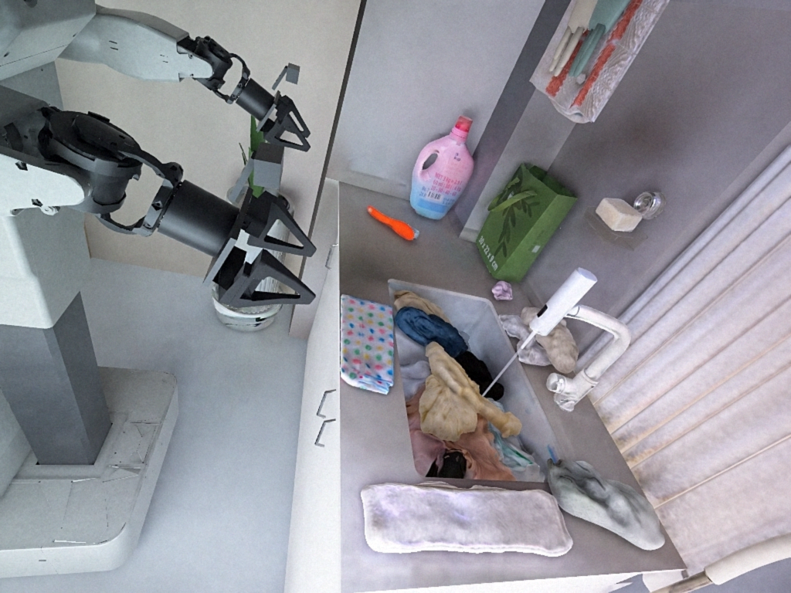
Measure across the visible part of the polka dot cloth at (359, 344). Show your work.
Actual size ≈ 11.2 cm
Endpoints: (340, 344), (393, 344)
Apparent size = 393 - 340 = 53 px
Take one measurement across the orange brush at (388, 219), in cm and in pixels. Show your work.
Actual size ≈ 19.6 cm
Endpoints: (368, 206), (417, 238)
Apparent size = √((417 - 368)² + (238 - 206)²) = 59 px
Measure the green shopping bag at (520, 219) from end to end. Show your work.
Actual size ≈ 34.2 cm
Endpoints: (487, 267), (552, 175)
Apparent size = √((552 - 487)² + (267 - 175)²) = 113 px
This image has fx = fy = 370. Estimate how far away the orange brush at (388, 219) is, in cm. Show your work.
Depth = focal length · actual size / apparent size = 370 · 19.6 / 59 = 122.9 cm
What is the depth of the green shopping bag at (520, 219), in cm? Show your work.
Depth = focal length · actual size / apparent size = 370 · 34.2 / 113 = 112.0 cm
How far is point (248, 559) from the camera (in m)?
1.124
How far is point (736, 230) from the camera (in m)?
0.671
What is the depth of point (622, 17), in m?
0.582
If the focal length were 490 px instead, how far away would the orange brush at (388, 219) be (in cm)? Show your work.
Depth = focal length · actual size / apparent size = 490 · 19.6 / 59 = 162.8 cm
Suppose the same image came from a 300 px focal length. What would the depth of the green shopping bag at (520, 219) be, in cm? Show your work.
Depth = focal length · actual size / apparent size = 300 · 34.2 / 113 = 90.8 cm
